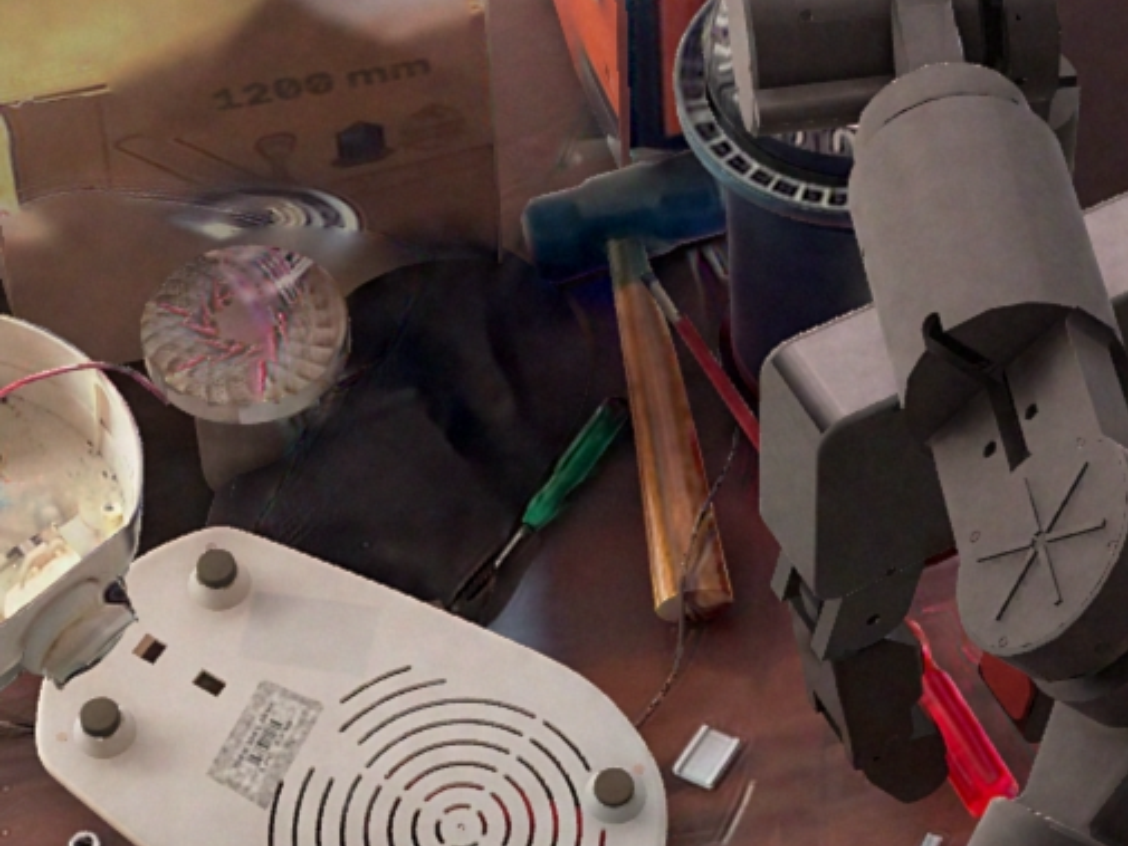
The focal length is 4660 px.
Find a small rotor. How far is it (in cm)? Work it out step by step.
Pixel: (266, 358)
Edge pixels: (203, 254), (303, 439)
Span in the image = √((303 - 203)² + (439 - 254)²) = 210 px
Actual span ≈ 9.2 cm
Distance = focal length · actual span / span in the image = 4660 · 9.2 / 210 = 204.2 cm
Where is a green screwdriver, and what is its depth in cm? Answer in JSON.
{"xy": [606, 425], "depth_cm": 208.3}
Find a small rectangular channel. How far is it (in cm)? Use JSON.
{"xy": [691, 766], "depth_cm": 197.9}
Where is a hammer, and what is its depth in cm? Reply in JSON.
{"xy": [588, 228], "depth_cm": 212.3}
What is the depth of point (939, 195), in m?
1.474
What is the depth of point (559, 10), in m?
2.242
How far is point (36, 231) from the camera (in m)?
2.033
